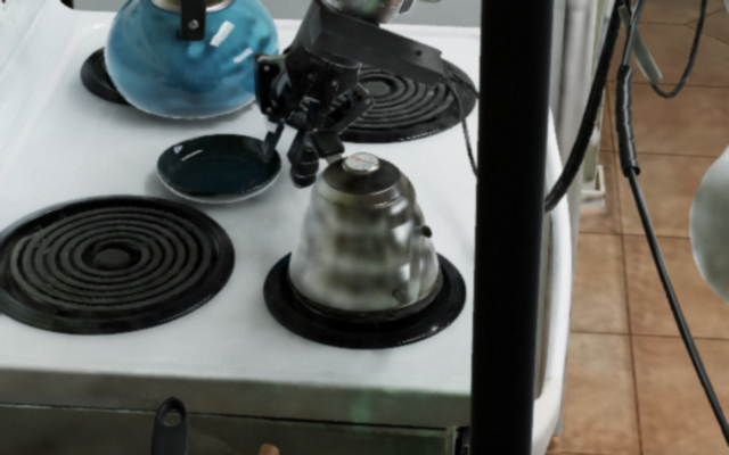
Query: Estimate how far from the lens the spot at pixel (x=686, y=191) is.
A: 4 ft
B: 21 ft
C: 11 ft
D: 6 ft
Result: C: 11 ft
Query: Estimate how far from the lens the silver gooseneck kettle @ (x=391, y=246) is.
A: 5 ft
B: 9 ft
Result: A: 5 ft
Query: Estimate how far from the lens the spot at pixel (x=302, y=52) is.
A: 1 ft
B: 2 ft
C: 3 ft
D: 5 ft
Result: D: 5 ft
Query: Estimate how far from the lens the spot at pixel (x=114, y=69) is.
A: 13 ft
B: 28 ft
C: 59 ft
D: 6 ft
Result: D: 6 ft
Query: Estimate how far from the lens the dark small dish @ (x=201, y=170) is.
A: 6 ft
B: 9 ft
C: 15 ft
D: 23 ft
Result: A: 6 ft
